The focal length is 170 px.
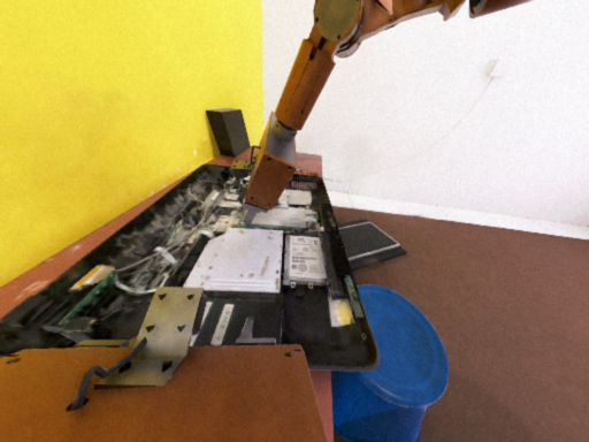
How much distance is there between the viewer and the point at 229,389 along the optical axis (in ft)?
0.241

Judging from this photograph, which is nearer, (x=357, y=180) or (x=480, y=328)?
(x=480, y=328)

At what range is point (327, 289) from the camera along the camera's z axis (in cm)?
26.0

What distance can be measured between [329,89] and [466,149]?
3.747 ft

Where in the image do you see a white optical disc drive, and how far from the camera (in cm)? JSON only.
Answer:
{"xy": [242, 253], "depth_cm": 28.1}

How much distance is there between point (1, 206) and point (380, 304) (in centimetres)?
78.5

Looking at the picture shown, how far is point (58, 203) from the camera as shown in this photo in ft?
0.953

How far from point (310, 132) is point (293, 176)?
3.347 feet

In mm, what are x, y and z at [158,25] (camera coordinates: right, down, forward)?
(-330, -473, 417)

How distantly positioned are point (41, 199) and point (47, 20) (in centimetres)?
26.4

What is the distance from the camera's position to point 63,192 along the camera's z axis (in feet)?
0.969

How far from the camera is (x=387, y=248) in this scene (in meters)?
1.027

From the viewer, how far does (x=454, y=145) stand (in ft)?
4.315

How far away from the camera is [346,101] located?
123.4cm

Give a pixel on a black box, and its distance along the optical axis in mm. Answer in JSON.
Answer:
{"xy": [232, 138], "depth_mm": 702}

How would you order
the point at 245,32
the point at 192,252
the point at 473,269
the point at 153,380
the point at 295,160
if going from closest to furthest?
1. the point at 153,380
2. the point at 295,160
3. the point at 192,252
4. the point at 245,32
5. the point at 473,269

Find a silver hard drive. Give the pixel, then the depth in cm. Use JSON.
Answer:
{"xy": [305, 257], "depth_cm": 29.2}

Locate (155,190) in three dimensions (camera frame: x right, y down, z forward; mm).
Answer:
(-384, -84, 477)

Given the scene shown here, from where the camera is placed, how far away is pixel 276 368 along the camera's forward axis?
0.087 meters

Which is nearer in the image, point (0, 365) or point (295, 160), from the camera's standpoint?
point (0, 365)
